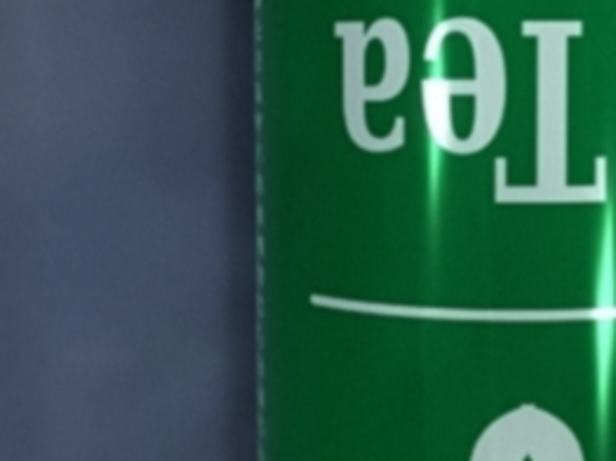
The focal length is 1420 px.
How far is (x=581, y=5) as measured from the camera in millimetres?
123

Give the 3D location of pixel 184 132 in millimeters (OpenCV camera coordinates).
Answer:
(-15, -12, 177)

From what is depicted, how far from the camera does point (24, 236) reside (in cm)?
17.6

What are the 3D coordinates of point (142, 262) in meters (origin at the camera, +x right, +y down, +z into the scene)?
(-0.020, 0.004, 0.178)

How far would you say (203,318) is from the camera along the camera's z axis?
0.180 metres

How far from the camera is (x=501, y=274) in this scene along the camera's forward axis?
12.6cm

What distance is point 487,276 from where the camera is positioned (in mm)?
126

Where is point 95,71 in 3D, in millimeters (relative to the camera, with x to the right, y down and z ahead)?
(-26, -19, 174)

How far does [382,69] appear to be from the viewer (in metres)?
0.127

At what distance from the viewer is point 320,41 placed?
0.132 m

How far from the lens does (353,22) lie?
0.422 ft

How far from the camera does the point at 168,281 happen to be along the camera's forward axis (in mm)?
179
